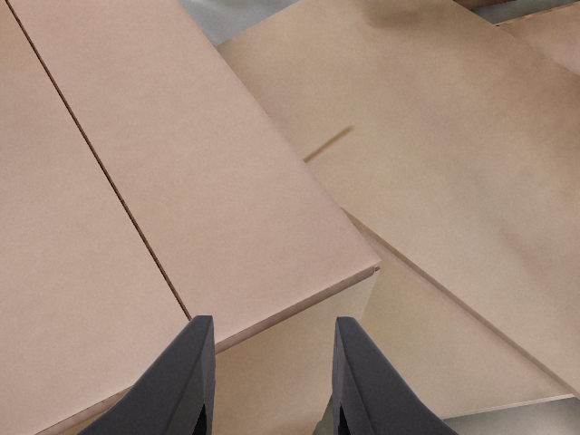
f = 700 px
Question: Say whether point (150, 135) is located less than 600 millimetres from the camera that shot this. Reply YES or NO.
Answer: YES

Question: Say how far point (458, 80) is from point (150, 135). Don't use digits.
Answer: three hundred fifty-one millimetres

Question: Camera distance of point (314, 81)? Don't use digits.
Answer: five hundred twenty-one millimetres

Question: Point (517, 301) is it farther from camera than point (6, 379)? Reply YES or NO.
Answer: YES

Question: Can you tell how far point (387, 207) is from the camera? Don't use digits.
Answer: four hundred fifty-three millimetres

Question: Where along the depth axis is point (327, 260), counting from the camera? Don't use digits.
Answer: two hundred twenty-five millimetres

Question: Guess how far point (458, 80) is from the lens. Don't use digits.
Answer: five hundred forty-one millimetres

Question: Distance between point (327, 260) and point (517, 301) please
Don't use digits.
Answer: two hundred thirty-five millimetres

